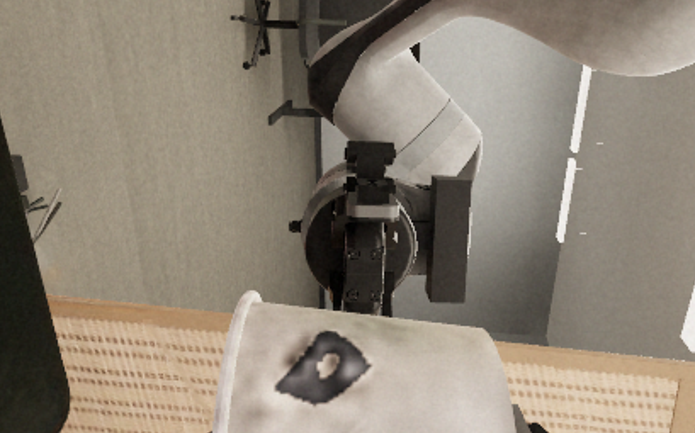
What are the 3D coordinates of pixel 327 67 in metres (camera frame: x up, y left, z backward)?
(0.128, 0.014, -0.408)

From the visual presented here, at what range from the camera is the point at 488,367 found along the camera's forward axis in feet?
0.434

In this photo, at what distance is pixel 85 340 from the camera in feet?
3.031

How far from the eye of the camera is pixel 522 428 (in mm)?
135

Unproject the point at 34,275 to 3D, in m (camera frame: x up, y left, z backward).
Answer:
(-0.074, 0.418, -0.726)

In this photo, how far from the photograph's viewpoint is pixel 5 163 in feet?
2.142

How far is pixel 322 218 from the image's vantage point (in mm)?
328

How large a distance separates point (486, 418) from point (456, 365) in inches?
0.55

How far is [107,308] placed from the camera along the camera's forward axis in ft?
2.945

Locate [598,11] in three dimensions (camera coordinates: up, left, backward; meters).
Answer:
(0.114, -0.140, -0.252)

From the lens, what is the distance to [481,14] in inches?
12.21

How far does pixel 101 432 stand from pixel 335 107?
827mm

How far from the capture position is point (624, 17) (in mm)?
246

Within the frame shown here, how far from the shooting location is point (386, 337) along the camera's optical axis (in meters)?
0.140

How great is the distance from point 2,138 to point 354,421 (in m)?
0.684

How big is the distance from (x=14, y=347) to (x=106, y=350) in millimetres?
224

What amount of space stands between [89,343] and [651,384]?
0.932m
